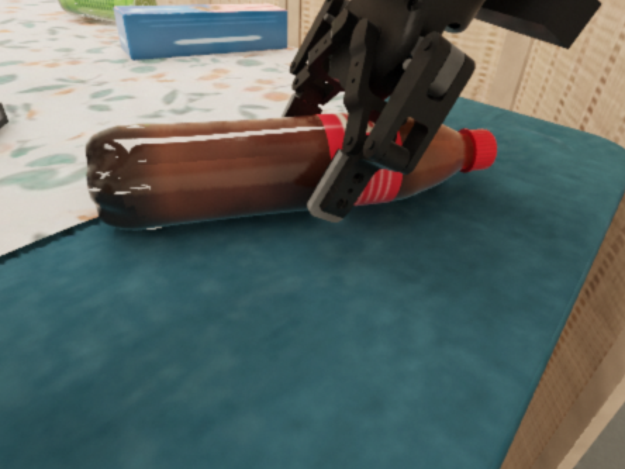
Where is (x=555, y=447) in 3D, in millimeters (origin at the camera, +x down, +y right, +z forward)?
(250, 287, 492)

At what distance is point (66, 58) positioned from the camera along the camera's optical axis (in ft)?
1.686

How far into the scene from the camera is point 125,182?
0.217m

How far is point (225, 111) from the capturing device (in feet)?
1.319

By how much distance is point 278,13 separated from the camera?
0.574 meters

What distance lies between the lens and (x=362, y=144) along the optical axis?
0.204m

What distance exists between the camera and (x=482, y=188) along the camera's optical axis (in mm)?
310

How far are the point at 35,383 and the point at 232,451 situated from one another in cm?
8.3

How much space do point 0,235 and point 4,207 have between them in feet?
0.099

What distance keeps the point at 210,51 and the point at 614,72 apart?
18.55 inches

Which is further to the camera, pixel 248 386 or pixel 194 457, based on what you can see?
pixel 248 386

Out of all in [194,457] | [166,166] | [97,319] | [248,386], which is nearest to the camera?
[194,457]

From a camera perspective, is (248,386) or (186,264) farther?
(186,264)

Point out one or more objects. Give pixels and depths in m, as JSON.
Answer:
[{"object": "green cylindrical pack", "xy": [90, 2], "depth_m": 0.647}, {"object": "cola bottle", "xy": [125, 186], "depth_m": 0.218}]

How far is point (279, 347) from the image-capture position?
18.8cm

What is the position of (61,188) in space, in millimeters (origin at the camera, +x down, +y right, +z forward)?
(-30, -158, 281)

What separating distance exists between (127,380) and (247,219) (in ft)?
0.389

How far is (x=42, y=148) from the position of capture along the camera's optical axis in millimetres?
326
